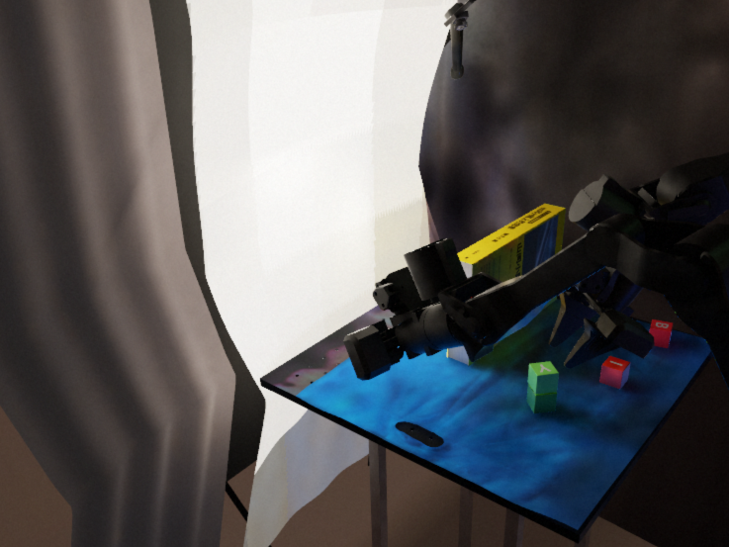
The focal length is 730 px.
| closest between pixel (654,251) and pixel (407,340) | Pixel (654,251). |
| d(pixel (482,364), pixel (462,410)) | 12.3 cm. |
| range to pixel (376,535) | 120.1 cm. |
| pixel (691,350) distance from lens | 110.3 cm. |
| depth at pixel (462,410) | 98.2 cm. |
